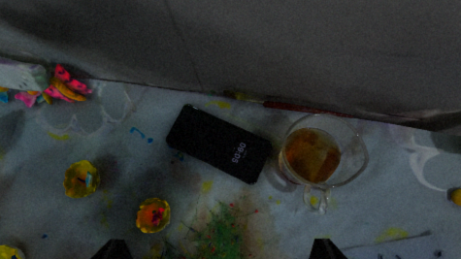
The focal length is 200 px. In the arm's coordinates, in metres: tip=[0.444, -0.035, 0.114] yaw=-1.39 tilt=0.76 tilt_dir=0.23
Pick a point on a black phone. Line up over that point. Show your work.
Black phone: pixel (248, 155)
Spot straight below the gripper: (234, 206)
Error right in the picture ~ 0.023 m
Error up in the picture ~ 0.079 m
Picture right, in the arm's axes = (cos(yaw), sin(yaw)) = (cos(-1.39), sin(-1.39)) = (0.180, -0.984)
Picture up, in the arm's axes = (-sin(yaw), cos(yaw)) = (0.984, 0.180)
Move = error right * picture right + error up * picture up = 0.023 * (0.180, -0.984) + 0.079 * (0.984, 0.180) = (0.082, -0.008) m
New position = tip + move = (0.444, -0.035) + (0.082, -0.008) = (0.526, -0.043) m
Distance to move = sqrt(0.082**2 + (-0.008)**2) = 0.082 m
Lined up already (within 0.02 m)? 0.082 >= 0.02, so no
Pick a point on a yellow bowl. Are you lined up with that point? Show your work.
Yellow bowl: pixel (74, 186)
Spot straight below the gripper: (234, 206)
Error right in the picture ~ -0.263 m
Error up in the picture ~ 0.032 m
Picture right, in the arm's axes = (cos(yaw), sin(yaw)) = (cos(-1.39), sin(-1.39)) = (0.180, -0.984)
Picture up, in the arm's axes = (-sin(yaw), cos(yaw)) = (0.984, 0.180)
Move = error right * picture right + error up * picture up = -0.263 * (0.180, -0.984) + 0.032 * (0.984, 0.180) = (-0.016, 0.265) m
New position = tip + move = (0.444, -0.035) + (-0.016, 0.265) = (0.428, 0.230) m
Distance to move = sqrt((-0.016)**2 + 0.265**2) = 0.265 m
Lined up (within 0.02 m)? 0.265 >= 0.02, so no
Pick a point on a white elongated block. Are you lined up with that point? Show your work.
White elongated block: pixel (29, 74)
Spot straight below the gripper: (234, 206)
Error right in the picture ~ -0.321 m
Error up in the picture ~ 0.205 m
Picture right, in the arm's axes = (cos(yaw), sin(yaw)) = (cos(-1.39), sin(-1.39)) = (0.180, -0.984)
Picture up, in the arm's axes = (-sin(yaw), cos(yaw)) = (0.984, 0.180)
Move = error right * picture right + error up * picture up = -0.321 * (0.180, -0.984) + 0.205 * (0.984, 0.180) = (0.144, 0.353) m
New position = tip + move = (0.444, -0.035) + (0.144, 0.353) = (0.588, 0.318) m
Distance to move = sqrt(0.144**2 + 0.353**2) = 0.381 m
Lined up (within 0.02 m)? 0.381 >= 0.02, so no
